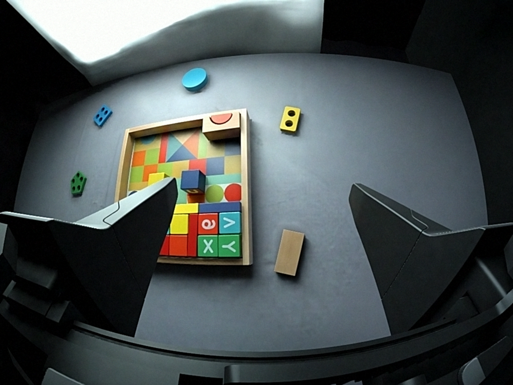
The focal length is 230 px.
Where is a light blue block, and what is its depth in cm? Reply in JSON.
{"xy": [234, 219], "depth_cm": 30.6}
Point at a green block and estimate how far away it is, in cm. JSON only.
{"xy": [209, 250], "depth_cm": 30.1}
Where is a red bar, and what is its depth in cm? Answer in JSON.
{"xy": [193, 234], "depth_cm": 30.9}
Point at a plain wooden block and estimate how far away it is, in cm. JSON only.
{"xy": [289, 255], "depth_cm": 30.5}
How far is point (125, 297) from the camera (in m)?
0.065
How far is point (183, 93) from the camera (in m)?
0.417
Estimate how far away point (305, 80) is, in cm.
38.4
